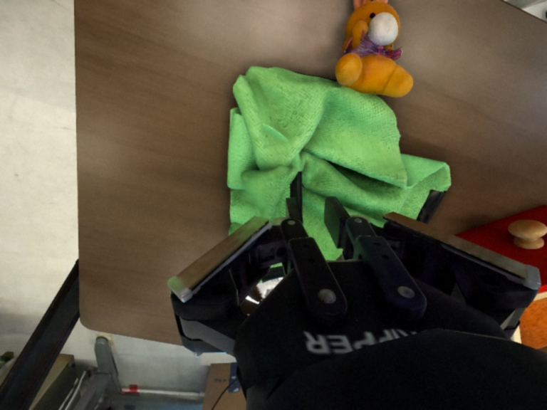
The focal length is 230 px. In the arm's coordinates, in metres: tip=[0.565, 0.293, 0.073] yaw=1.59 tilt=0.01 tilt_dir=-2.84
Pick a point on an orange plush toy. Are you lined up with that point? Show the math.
Orange plush toy: at (366, 65)
Going straight down, the gripper lands at: (301, 189)
Error right in the image ≈ 0.041 m
Error up in the image ≈ 0.095 m
Image right, in the arm's axes = (cos(yaw), sin(yaw)) = (cos(1.59), sin(1.59)) = (-0.019, 1.000)
Image up, in the arm's axes = (-sin(yaw), cos(yaw)) = (-1.000, -0.019)
Move = error right × image right + error up × image up = 0.041 × (-0.019, 1.000) + 0.095 × (-1.000, -0.019) = (-0.096, 0.039) m
Goal = tip + move = (0.565, 0.293) + (-0.096, 0.039) = (0.469, 0.332) m
Length of the move = √((-0.096)² + 0.039²) = 0.104 m
Lined up (within 0.02 m)? 0.104 ≥ 0.02, so no
